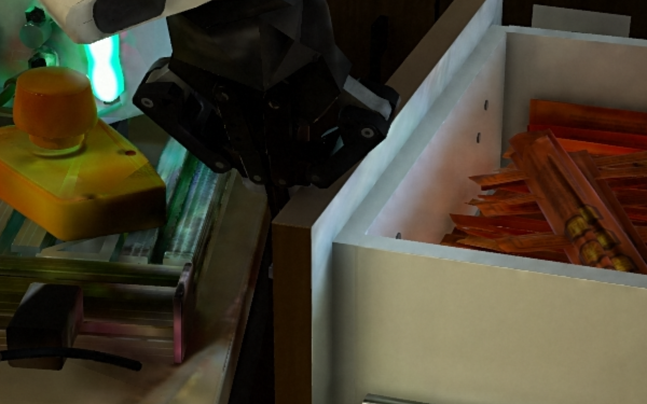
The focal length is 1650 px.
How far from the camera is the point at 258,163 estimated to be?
2.594 ft

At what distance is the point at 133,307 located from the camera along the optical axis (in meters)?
0.81

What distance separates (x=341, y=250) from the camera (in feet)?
2.62

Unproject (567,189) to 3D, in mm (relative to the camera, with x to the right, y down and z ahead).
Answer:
(142, -8, 961)

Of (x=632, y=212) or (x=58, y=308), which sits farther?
(x=632, y=212)

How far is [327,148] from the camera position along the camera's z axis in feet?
2.59

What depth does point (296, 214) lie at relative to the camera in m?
0.77

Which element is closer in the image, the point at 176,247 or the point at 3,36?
the point at 176,247

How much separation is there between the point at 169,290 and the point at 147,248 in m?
0.04

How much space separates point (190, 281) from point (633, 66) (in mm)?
374

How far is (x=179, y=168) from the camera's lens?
0.94 meters

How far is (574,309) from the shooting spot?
0.77 metres

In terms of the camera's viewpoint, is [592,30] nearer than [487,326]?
No

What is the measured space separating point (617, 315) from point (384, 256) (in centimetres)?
11.4

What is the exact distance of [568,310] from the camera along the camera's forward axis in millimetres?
772

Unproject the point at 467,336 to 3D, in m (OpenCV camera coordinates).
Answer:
(0.069, 0.065, 0.794)

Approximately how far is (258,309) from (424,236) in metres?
0.40
